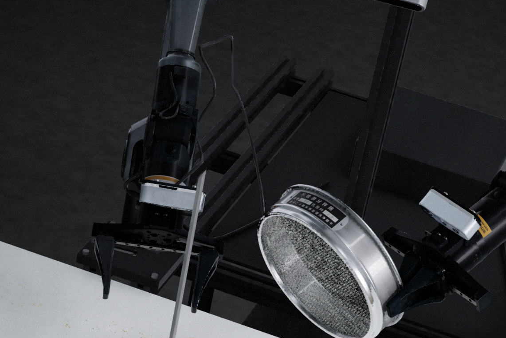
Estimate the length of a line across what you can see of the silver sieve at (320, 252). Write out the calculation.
Physical size: about 19.4 cm
Edge pixels: (277, 202), (384, 327)
Size in pixels = sqrt((384 - 277)^2 + (327 - 202)^2) = 165 px
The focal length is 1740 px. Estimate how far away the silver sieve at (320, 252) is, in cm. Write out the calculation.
Distance from the camera = focal length * physical size / size in pixels = 1740 * 19.4 / 165 = 204.6 cm
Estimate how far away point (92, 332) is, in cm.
228.9
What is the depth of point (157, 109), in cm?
220.6
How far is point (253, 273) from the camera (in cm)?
253.6
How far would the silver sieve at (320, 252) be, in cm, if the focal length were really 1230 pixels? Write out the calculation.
Distance from the camera = focal length * physical size / size in pixels = 1230 * 19.4 / 165 = 144.6 cm
